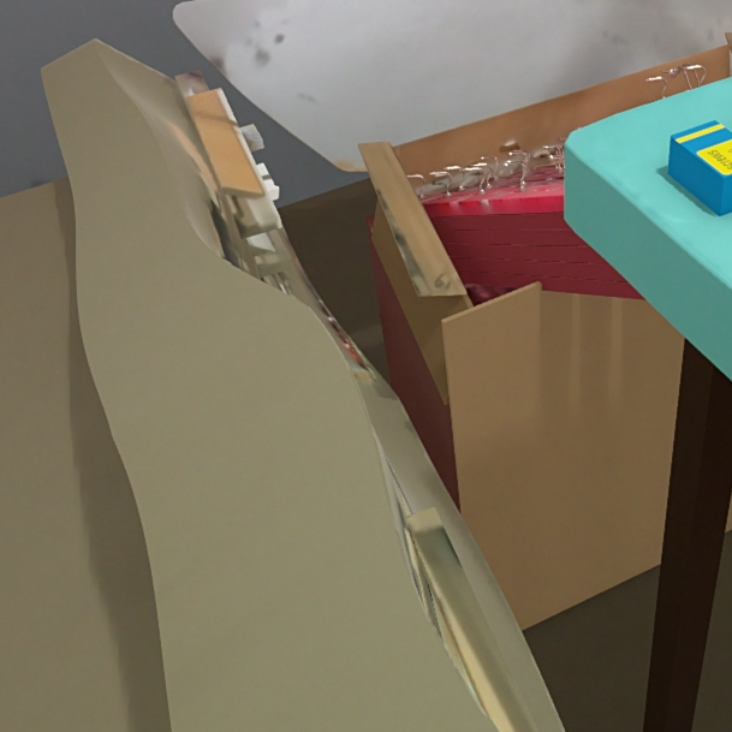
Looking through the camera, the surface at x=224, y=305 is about 0.90 metres away.
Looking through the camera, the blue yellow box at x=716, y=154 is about 0.69 metres away.
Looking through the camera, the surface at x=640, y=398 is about 1.41 metres away.
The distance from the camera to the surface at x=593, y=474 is 1.46 metres.
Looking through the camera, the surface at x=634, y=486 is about 1.52 metres away.
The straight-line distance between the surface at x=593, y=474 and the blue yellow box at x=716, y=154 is 0.83 metres.
